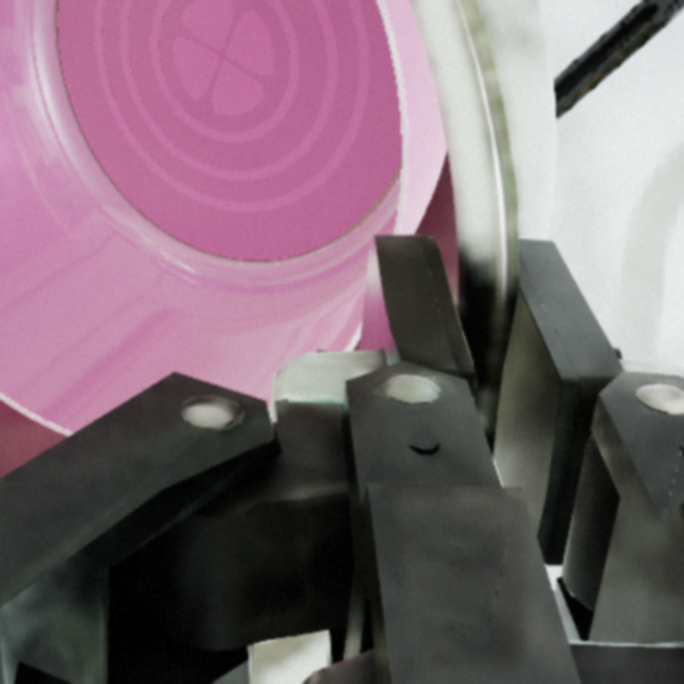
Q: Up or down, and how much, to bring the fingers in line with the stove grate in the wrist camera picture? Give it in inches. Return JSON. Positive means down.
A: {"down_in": -0.1}
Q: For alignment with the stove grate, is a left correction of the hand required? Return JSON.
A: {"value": false}
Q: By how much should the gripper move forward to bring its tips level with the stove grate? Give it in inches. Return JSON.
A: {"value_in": 3.9}
